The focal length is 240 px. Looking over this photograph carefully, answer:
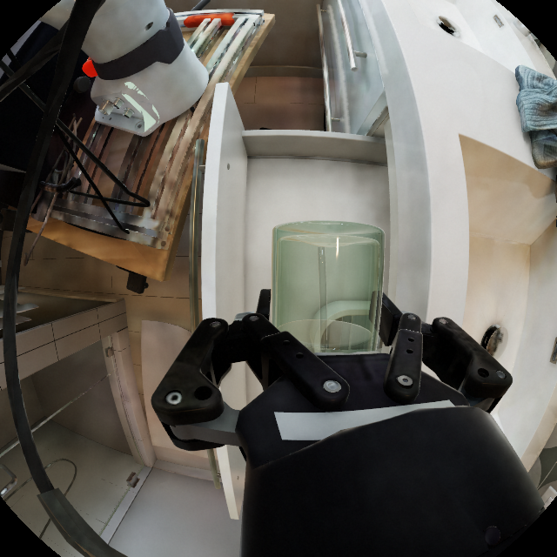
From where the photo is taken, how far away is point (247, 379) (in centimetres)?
47.6

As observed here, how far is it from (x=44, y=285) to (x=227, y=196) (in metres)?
1.721

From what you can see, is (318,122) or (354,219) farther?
(318,122)

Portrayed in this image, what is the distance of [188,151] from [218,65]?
0.170 metres

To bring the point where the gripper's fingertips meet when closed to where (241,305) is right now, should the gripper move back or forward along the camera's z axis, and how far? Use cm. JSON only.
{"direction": "forward", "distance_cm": 26.3}

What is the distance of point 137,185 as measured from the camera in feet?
1.065

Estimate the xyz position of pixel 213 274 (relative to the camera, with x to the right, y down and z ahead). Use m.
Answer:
(-0.072, -0.004, 0.265)

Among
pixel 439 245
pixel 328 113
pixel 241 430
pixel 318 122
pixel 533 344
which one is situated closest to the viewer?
pixel 241 430

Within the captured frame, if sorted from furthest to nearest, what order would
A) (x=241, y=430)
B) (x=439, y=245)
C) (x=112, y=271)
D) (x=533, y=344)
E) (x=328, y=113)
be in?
(x=112, y=271) → (x=328, y=113) → (x=533, y=344) → (x=439, y=245) → (x=241, y=430)

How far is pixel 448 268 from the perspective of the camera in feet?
0.613

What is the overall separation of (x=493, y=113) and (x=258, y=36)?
436mm

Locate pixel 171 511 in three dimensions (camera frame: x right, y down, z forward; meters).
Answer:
(-0.598, 1.296, 0.813)

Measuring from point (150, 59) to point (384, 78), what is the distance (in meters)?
0.296

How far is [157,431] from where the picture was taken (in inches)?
46.03

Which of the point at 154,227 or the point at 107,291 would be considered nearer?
the point at 154,227

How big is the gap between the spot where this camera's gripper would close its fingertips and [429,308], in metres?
0.109

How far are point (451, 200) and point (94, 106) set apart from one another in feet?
2.036

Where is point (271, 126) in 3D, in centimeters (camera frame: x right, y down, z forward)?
(-3.1, -72.9, 101.3)

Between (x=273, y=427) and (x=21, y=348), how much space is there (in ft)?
2.989

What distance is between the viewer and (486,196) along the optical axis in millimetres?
235

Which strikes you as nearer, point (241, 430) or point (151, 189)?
point (241, 430)

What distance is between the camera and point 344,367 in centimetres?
8.6

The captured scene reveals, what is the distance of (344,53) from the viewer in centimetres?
36.9

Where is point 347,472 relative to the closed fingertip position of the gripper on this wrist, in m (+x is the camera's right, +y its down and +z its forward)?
(-0.020, 0.017, -0.140)

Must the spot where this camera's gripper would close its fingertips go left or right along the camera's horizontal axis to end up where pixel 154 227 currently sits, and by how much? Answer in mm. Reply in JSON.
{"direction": "left", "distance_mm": 203}

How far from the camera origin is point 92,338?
823 mm

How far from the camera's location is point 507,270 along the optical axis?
1.015 ft
